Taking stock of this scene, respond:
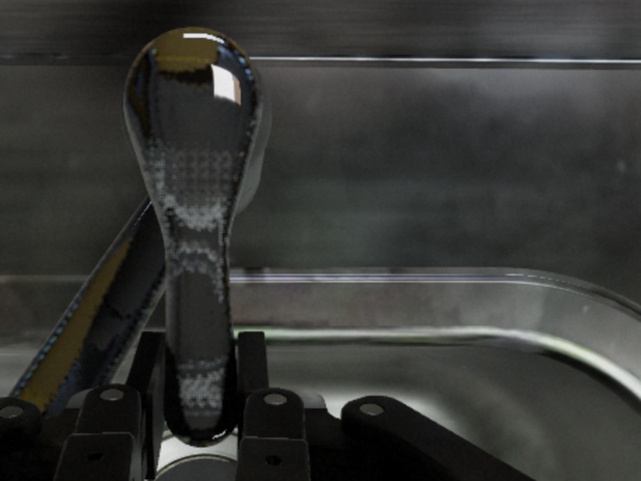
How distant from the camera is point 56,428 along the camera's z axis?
146 millimetres

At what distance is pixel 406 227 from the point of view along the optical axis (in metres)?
0.309

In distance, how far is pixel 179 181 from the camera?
19.1 centimetres

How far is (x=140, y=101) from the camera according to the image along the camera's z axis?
0.196 m

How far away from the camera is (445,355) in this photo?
1.348ft

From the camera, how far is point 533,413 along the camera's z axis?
41.5 cm

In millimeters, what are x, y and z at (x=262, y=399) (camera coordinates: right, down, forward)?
(-12, 32, 152)

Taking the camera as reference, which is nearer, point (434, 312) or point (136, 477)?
point (136, 477)

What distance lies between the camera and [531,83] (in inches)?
12.71

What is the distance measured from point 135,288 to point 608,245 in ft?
0.629

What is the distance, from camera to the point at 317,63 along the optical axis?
1.024 ft

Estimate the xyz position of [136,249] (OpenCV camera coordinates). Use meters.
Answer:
(-0.064, 0.003, 0.257)

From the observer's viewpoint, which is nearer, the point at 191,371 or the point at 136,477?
the point at 136,477

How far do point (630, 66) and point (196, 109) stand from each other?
21.2cm

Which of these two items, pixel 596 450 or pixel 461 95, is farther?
pixel 596 450

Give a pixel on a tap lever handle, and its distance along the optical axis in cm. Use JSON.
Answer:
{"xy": [178, 140], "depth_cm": 19.4}

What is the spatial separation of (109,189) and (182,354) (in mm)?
134

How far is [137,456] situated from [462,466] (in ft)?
0.187
